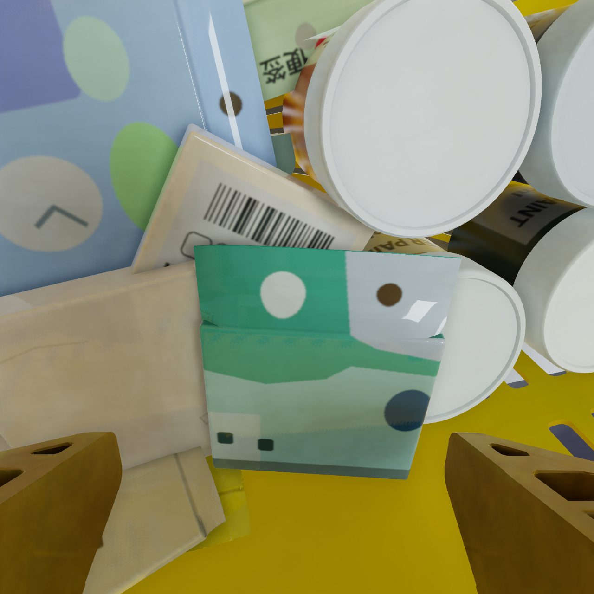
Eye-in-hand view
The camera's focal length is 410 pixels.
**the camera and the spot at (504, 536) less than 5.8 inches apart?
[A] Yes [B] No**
A

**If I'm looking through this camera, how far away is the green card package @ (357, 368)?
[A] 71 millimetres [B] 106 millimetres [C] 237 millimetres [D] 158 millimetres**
B

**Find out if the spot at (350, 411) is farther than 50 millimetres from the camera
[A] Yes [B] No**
A

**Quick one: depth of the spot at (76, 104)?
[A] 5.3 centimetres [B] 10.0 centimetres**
B

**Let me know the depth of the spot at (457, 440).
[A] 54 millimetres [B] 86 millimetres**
B

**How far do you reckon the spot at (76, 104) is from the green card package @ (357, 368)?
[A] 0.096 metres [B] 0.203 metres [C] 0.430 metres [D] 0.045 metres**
A

